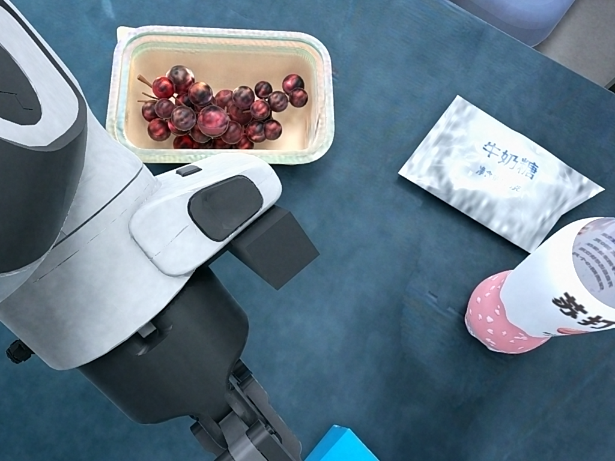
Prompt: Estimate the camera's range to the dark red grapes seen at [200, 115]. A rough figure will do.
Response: Roughly 44 cm.

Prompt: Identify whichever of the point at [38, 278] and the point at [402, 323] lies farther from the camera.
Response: The point at [402, 323].

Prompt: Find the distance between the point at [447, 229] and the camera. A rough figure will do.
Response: Roughly 49 cm.

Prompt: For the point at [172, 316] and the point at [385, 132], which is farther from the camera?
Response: The point at [385, 132].

